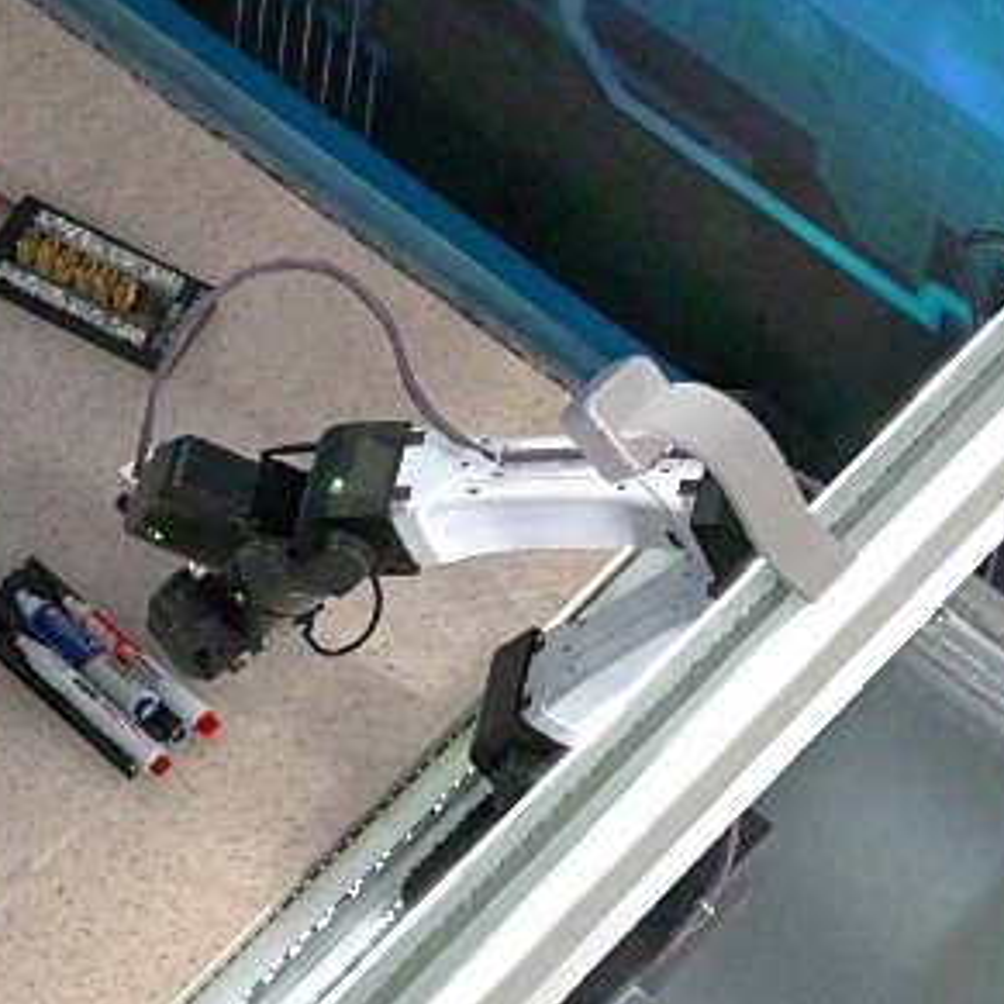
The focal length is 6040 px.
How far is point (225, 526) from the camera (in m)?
3.37
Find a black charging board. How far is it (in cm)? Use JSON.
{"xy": [46, 284], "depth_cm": 377.2}
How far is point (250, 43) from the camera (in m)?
3.90
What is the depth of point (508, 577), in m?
3.70
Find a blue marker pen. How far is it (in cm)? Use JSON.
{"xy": [122, 684], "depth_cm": 359.3}
